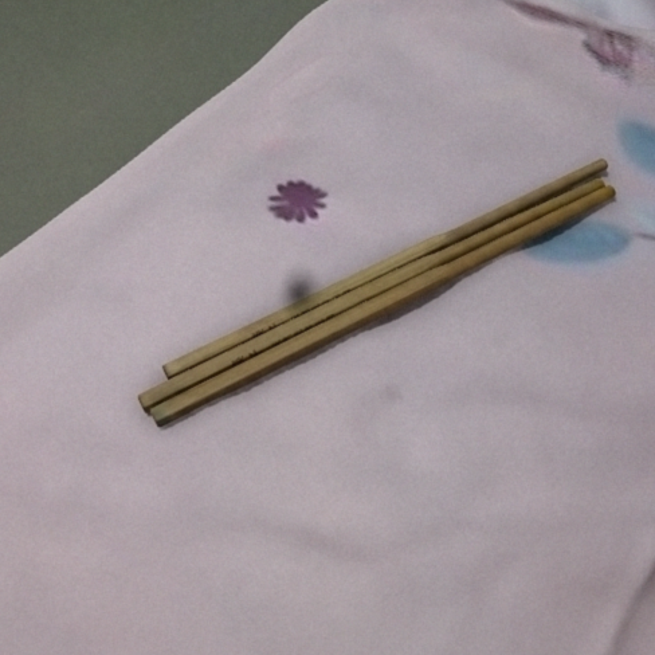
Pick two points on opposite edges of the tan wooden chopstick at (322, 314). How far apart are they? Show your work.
Physical span ≈ 21.4 cm
Edges: (141, 404), (598, 178)
Span in the image = √((598 − 141)² + (404 − 178)²) = 510 px
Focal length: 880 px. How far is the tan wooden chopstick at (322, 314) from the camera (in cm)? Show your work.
Distance from the camera = focal length × physical span / span in the image = 880 × 21.4 / 510 = 36.9 cm
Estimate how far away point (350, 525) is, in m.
0.309
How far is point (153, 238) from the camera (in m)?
0.398
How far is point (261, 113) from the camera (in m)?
0.434
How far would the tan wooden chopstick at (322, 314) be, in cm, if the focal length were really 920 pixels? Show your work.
Distance from the camera = focal length × physical span / span in the image = 920 × 21.4 / 510 = 38.6 cm
